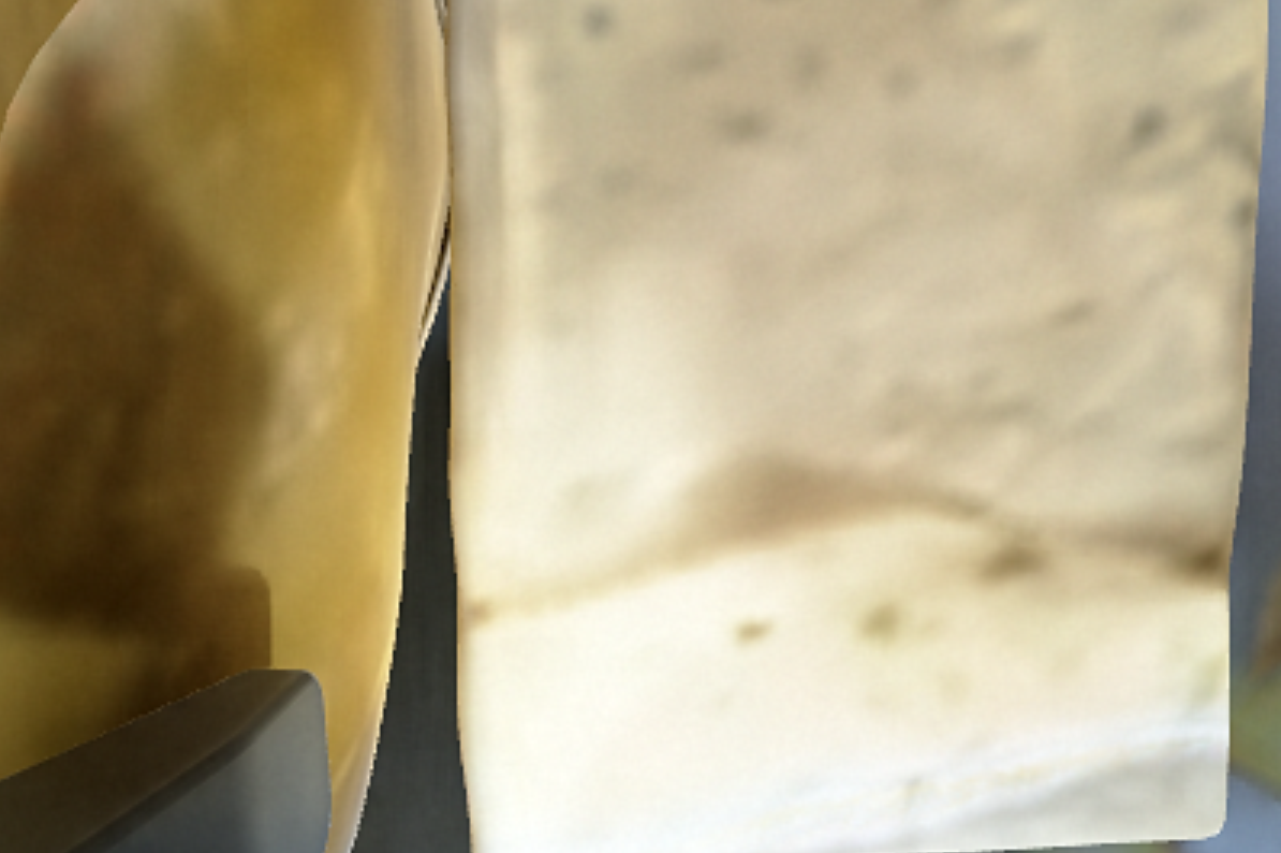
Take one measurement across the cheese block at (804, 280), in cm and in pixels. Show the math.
Real size ≈ 5.2 cm
Edges: (451, 280), (1251, 280)
Size in pixels = 1251 - 451 = 800 px
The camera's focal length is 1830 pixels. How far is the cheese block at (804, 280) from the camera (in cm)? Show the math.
Distance from the camera = focal length · real size / size in pixels = 1830 · 5.2 / 800 = 11.9 cm
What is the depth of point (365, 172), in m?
0.110
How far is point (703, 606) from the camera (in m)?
0.125
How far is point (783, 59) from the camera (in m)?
0.113
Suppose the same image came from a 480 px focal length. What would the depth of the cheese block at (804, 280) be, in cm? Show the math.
Distance from the camera = focal length · real size / size in pixels = 480 · 5.2 / 800 = 3.1 cm
